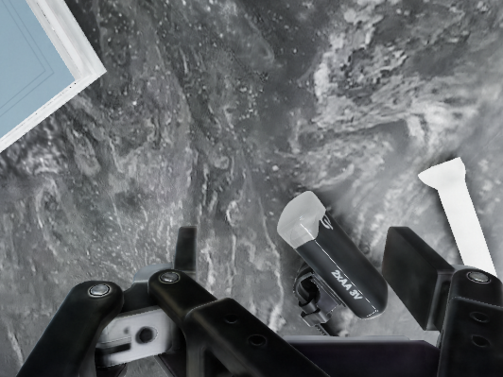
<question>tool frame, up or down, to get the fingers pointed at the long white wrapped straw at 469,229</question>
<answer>down</answer>
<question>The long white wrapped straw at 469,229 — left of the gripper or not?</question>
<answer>no</answer>
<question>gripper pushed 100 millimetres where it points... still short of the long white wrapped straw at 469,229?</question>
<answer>no</answer>
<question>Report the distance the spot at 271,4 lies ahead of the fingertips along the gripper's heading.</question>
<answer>106 millimetres</answer>
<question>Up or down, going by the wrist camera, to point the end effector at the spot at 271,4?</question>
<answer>up</answer>
